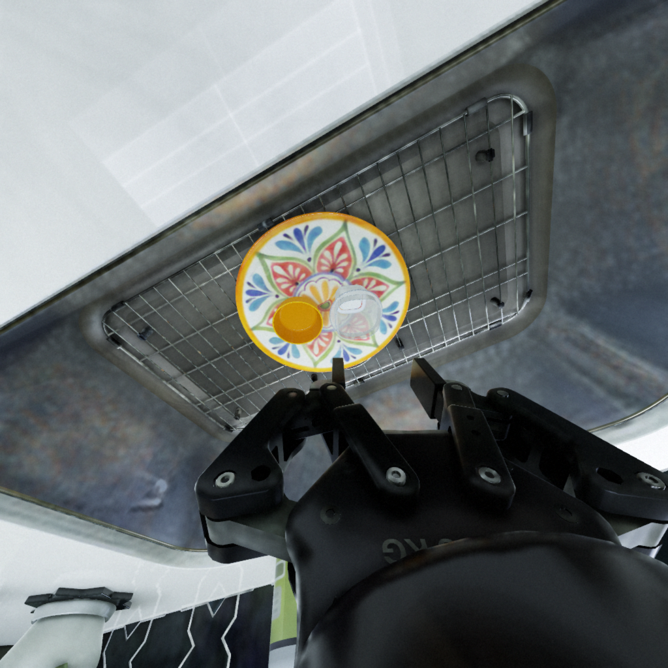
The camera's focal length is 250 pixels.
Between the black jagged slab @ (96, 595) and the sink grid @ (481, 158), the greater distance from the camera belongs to the black jagged slab.
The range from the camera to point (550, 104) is 27.9 cm.
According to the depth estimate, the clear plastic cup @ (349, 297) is 32.2 cm from the camera.
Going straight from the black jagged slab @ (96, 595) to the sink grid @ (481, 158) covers 83.7 cm.
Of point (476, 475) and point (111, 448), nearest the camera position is point (476, 475).
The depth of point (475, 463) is 7.1 cm.
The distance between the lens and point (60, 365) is 33.7 cm.
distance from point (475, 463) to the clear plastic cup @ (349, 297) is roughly 26.6 cm
